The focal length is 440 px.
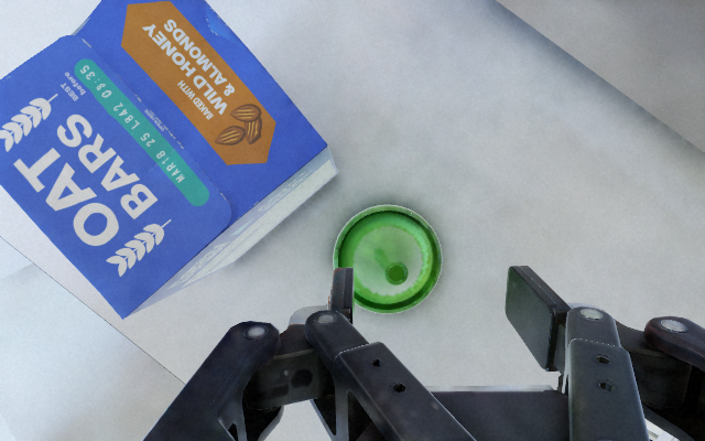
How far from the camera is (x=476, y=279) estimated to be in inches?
11.27

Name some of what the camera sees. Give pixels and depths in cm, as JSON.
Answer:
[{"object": "blue food box", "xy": [159, 131], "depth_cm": 15.1}]

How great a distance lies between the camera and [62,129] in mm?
149

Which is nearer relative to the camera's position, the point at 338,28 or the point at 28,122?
the point at 28,122

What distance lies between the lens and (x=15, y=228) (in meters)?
0.29

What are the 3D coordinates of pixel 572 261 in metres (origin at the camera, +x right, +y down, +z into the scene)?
(0.144, 0.027, 0.286)

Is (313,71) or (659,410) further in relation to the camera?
(313,71)

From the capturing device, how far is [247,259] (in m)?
0.29

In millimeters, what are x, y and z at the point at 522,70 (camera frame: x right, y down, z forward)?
(110, -97, 282)

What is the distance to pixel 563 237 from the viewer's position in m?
0.28

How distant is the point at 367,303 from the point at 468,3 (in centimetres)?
20.5

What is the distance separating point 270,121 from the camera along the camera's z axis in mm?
148

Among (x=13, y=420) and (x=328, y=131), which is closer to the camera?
(x=328, y=131)

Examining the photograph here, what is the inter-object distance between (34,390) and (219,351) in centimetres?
59.2

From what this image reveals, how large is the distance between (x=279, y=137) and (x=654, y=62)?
19.9 cm

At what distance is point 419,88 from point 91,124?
19.5 centimetres

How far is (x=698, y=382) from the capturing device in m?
0.12

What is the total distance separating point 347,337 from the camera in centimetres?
11.1
